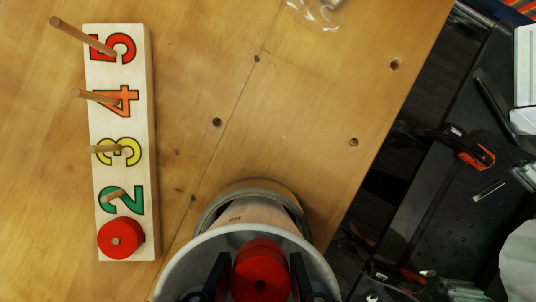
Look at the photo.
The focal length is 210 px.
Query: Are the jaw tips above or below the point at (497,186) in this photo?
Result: Below
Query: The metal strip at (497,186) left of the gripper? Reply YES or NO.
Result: NO
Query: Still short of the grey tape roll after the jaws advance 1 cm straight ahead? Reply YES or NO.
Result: YES
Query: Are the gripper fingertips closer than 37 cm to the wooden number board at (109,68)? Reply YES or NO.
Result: YES
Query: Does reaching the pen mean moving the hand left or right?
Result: Right!
